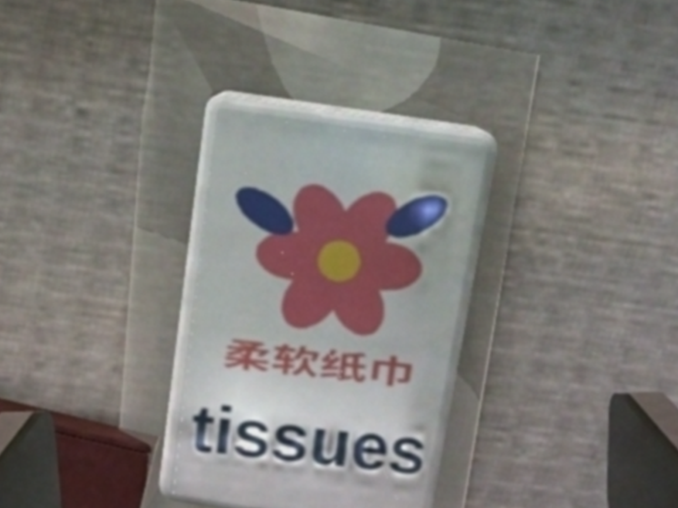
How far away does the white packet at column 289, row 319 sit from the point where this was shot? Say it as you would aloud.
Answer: nine inches
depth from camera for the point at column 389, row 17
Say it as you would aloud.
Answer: nine inches
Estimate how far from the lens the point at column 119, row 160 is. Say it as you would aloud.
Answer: nine inches
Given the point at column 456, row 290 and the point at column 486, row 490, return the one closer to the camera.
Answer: the point at column 456, row 290
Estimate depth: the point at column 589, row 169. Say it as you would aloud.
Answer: nine inches
